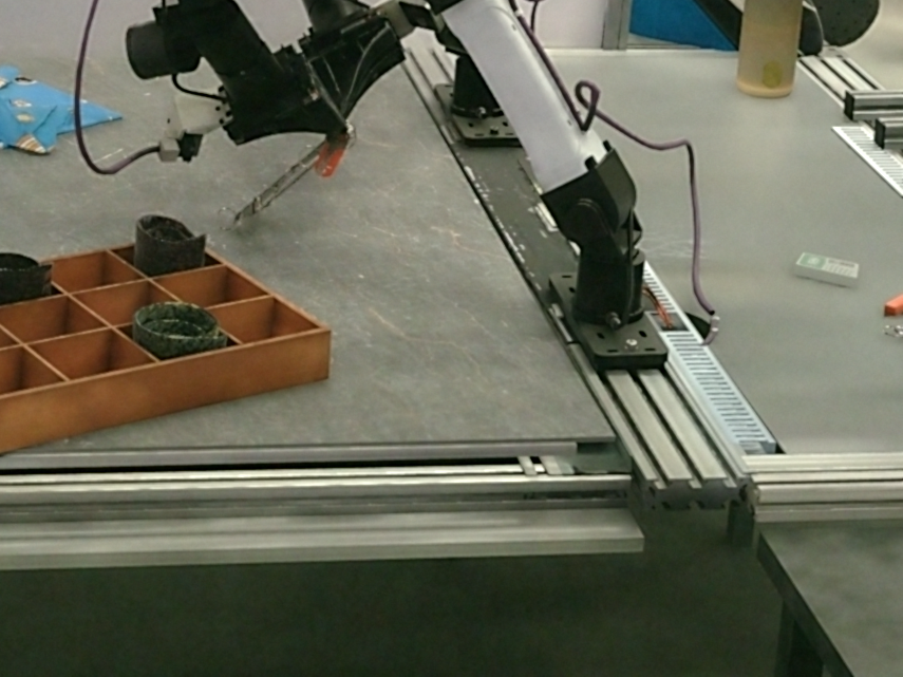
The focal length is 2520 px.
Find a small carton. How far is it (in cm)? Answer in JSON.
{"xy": [826, 266], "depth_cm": 253.7}
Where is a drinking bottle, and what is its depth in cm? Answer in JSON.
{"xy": [770, 73], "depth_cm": 308.4}
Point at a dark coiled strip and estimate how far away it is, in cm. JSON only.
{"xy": [184, 251], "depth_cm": 232.7}
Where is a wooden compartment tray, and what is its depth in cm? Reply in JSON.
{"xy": [10, 396], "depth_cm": 205.9}
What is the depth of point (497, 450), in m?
2.146
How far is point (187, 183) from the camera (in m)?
2.709
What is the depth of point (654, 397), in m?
2.245
